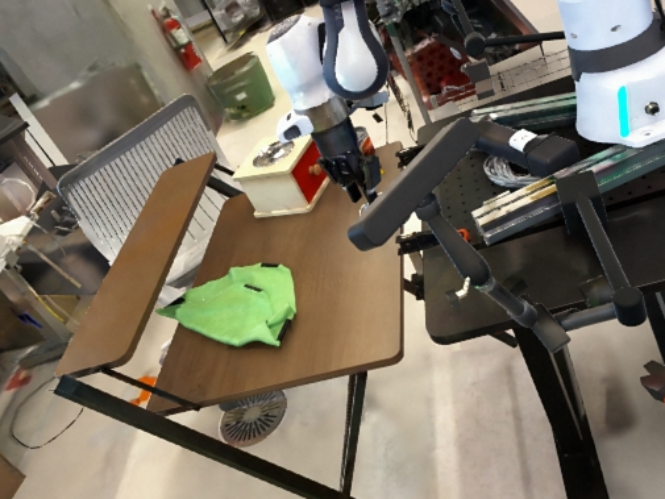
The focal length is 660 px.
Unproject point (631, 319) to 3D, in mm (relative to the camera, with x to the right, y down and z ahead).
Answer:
(293, 68, 660)

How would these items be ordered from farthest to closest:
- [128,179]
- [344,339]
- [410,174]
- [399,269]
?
[128,179] > [399,269] > [344,339] > [410,174]

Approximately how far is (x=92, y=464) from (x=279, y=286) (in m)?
1.310

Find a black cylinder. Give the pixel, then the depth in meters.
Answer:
(508, 142), 1.040 meters

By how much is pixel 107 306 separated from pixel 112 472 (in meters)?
1.128

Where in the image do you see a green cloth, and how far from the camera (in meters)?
[225,307], 1.211 meters

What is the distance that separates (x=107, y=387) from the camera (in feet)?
7.956

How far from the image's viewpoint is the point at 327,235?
1275mm

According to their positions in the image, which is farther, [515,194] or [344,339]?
[344,339]

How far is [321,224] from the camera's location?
131.2 centimetres

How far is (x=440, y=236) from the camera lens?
663mm

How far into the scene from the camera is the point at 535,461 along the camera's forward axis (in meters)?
1.536

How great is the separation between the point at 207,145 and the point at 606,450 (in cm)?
126.5

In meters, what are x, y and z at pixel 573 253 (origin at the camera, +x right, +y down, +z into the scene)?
(0.323, 0.005, 0.899)

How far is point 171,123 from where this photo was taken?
5.577 ft

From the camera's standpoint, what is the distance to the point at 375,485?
165.5cm

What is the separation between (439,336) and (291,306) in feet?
1.100

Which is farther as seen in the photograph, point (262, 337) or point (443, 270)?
point (262, 337)

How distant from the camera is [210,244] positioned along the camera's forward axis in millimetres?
1445
